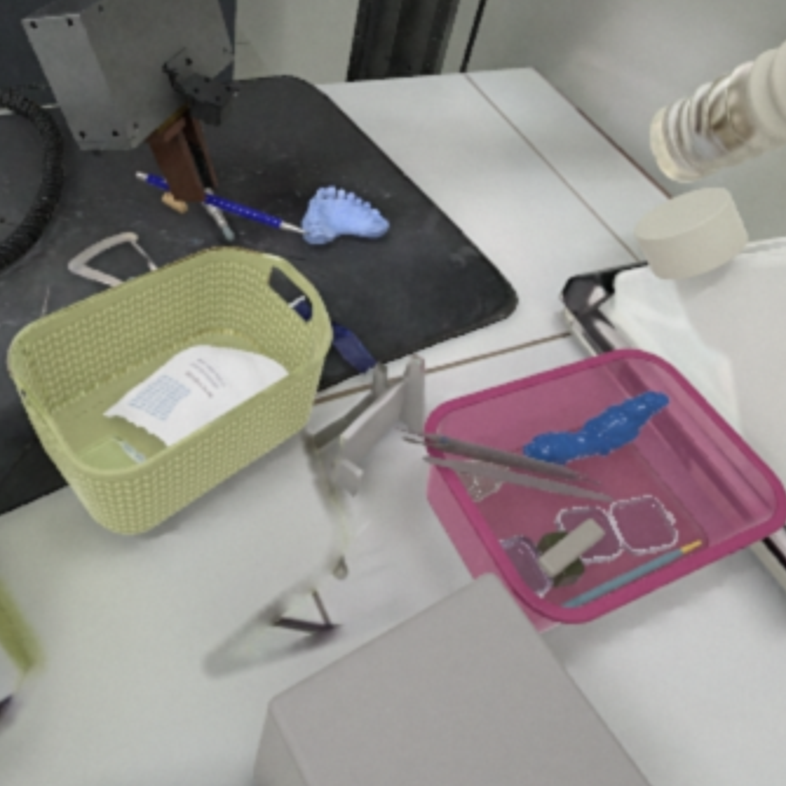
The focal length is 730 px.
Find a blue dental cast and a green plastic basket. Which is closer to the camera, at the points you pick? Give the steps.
Blue dental cast: pixel (339, 214), depth ≈ 64.0 cm
Green plastic basket: pixel (137, 484), depth ≈ 37.2 cm
Depths: 37.2 < 64.0
Closer: green plastic basket
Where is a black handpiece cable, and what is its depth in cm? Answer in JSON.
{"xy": [52, 165], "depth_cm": 61.8}
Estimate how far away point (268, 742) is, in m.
0.29
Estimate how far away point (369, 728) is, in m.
0.27
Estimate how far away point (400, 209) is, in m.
0.67
